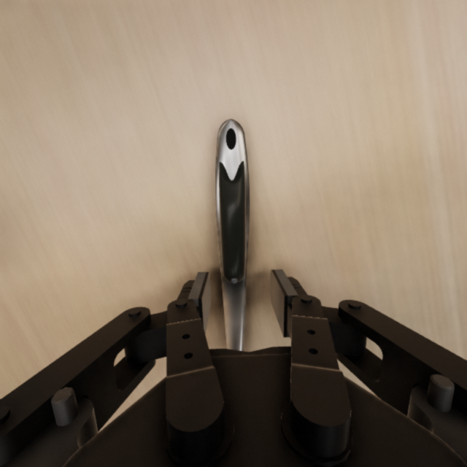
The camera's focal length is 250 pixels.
What is the Euclidean distance from the gripper fingertips to pixel (237, 110)?
Distance from the claw tips to pixel (237, 110) is estimated at 4.1in.
move needed by the fingertips to reach pixel (95, 37), gripper frame
Relative to the gripper's fingertips, pixel (95, 37) is positioned 3.1in left, 5.5in up and 0.7in forward.
Q: how far are the fingertips from pixel (186, 191)?
The distance separating pixel (186, 191) from the fingertips is 2.7in.
